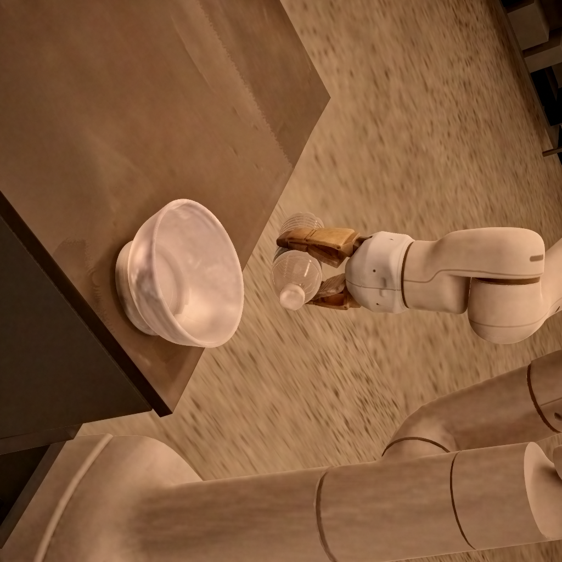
Which is nearest the camera out of the white bowl at 187,263 and the water bottle at 308,271?
white bowl
Check if point 483,516 is closer to camera than the drawer at 61,433. (Y/N)
N
Judging by depth only, is point 208,511 nearer to the viewer than point 145,292? (Y/N)
N
So how far away from us is point 430,455 in this picture in inches? Digits only.
50.7
